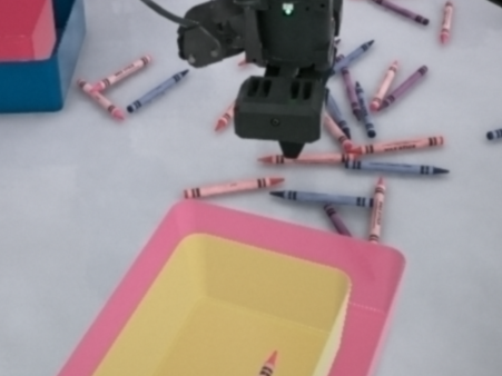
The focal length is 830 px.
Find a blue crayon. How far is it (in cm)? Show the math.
Pixel: (348, 162)
Edge pixels: (345, 164), (449, 171)
Size in the image = √((449 - 345)² + (171 - 164)²) = 104 px
Physical size ≈ 9.3 cm
Distance from the camera = focal length × physical size / size in the image = 830 × 9.3 / 104 = 74.2 cm
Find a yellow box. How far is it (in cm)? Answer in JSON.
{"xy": [209, 362], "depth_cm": 60.4}
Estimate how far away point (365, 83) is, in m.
0.882
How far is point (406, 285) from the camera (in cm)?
66.2
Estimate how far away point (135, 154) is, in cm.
81.9
